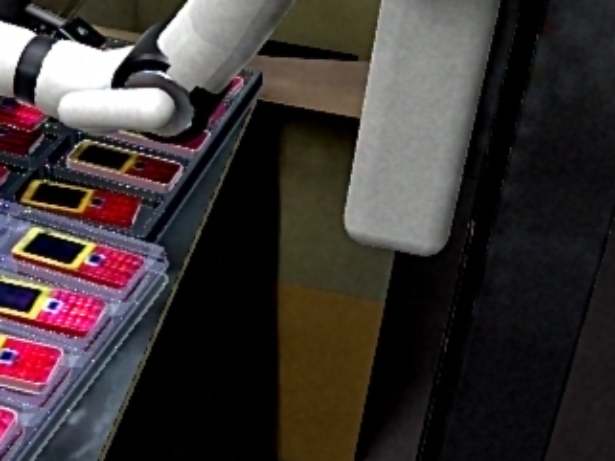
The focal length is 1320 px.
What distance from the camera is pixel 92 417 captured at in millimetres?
1122

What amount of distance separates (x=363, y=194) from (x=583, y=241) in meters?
0.199

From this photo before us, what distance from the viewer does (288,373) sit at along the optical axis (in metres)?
2.144

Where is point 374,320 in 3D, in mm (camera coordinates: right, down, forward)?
(101, 137, 2067)

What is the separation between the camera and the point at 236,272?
2.061 metres

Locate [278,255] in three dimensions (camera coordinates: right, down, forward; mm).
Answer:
(-45, 38, 2034)

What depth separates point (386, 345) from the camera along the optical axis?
255.8 centimetres

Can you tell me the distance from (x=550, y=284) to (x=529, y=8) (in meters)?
0.262

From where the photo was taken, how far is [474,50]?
1090mm

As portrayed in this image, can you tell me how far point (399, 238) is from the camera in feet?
3.893

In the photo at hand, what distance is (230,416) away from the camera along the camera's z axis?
2.206 meters

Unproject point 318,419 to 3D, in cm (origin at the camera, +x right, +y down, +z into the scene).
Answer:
(1.6, 30.5, 218.1)

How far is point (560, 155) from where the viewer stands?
3.811 ft

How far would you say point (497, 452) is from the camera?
1331 millimetres
